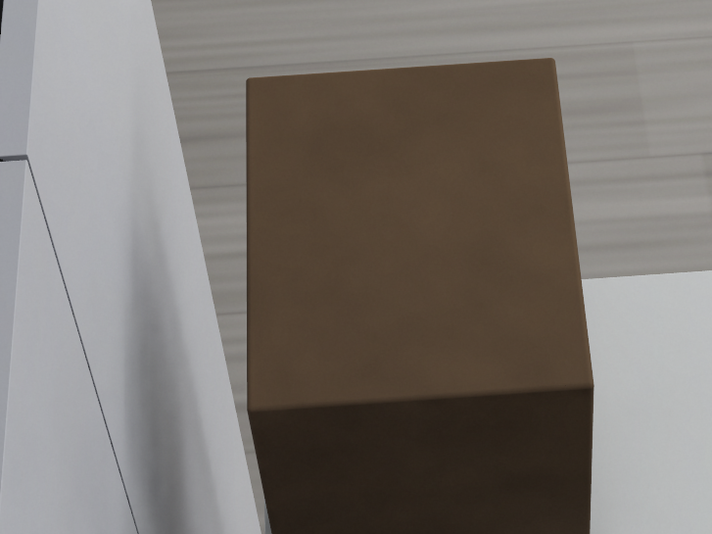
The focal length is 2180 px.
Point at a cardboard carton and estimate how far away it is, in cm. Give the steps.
Pixel: (435, 230)
Edge pixels: (246, 312), (585, 311)
Size in the image = sqrt((585 - 246)^2 + (312 - 311)^2) = 339 px
Actual size ≈ 20.0 cm
Distance = focal length * actual size / size in the image = 2180 * 20.0 / 339 = 128.6 cm
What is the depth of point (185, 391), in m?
1.588
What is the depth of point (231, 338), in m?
2.476
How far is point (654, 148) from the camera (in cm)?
263.5
